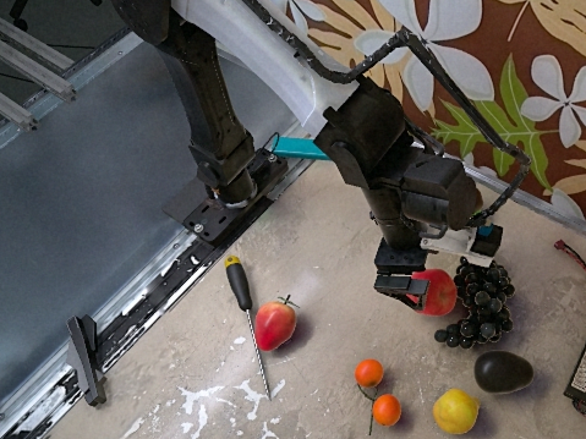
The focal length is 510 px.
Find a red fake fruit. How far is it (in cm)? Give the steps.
Pixel: (267, 334)
Edges: (263, 305), (287, 339)
Apparent size = √((287 − 263)² + (339 − 305)²) = 42 px
True size ≈ 6.1 cm
Distance from the camera = focal length × true size ÷ apparent size = 510 × 6.1 ÷ 42 = 74.1 cm
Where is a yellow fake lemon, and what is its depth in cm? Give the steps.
Pixel: (459, 421)
Edges: (444, 431), (466, 392)
Apparent size = √((466 − 444)² + (431 − 392)²) = 45 px
True size ≈ 5.9 cm
Distance from the camera = focal length × true size ÷ apparent size = 510 × 5.9 ÷ 45 = 66.9 cm
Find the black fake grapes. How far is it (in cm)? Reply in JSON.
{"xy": [488, 295], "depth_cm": 69.7}
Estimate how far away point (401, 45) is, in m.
0.450
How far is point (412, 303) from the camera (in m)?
0.673
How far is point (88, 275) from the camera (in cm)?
83.1
